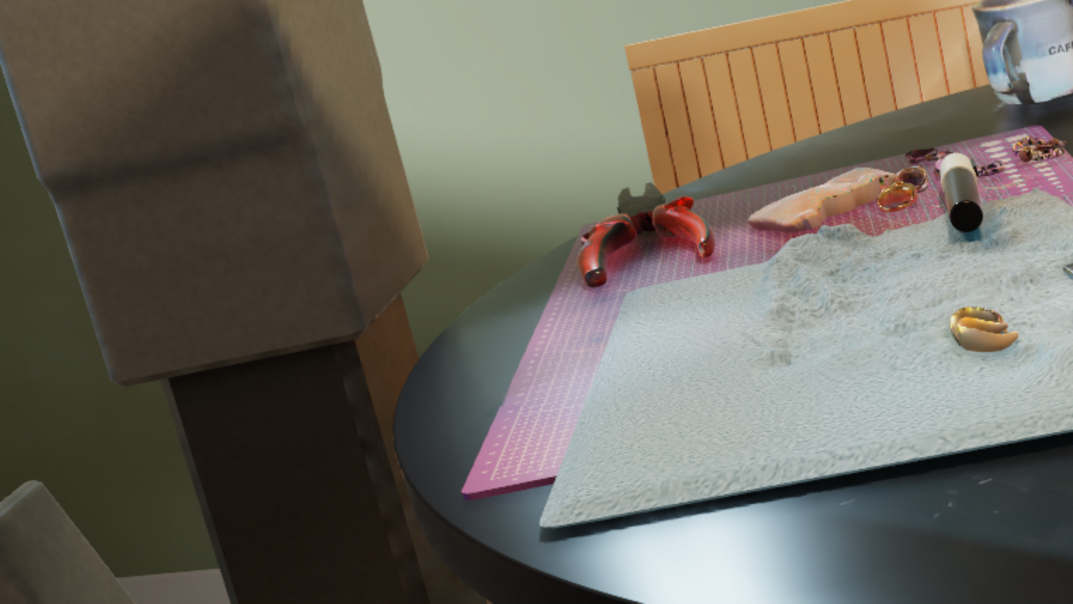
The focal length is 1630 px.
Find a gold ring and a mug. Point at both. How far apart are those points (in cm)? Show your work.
Gold ring: at (983, 332), depth ~ 63.1 cm
Mug: at (1034, 47), depth ~ 109.6 cm
Gap across the image ~ 20.1 cm
Depth gap = 109.6 - 63.1 = 46.5 cm
Total distance = sqrt(gap across the image**2 + depth gap**2) = sqrt(20.1**2 + 46.5**2) = 50.7 cm
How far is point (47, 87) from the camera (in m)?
0.89
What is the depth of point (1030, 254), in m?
0.73
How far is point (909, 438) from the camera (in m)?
0.57
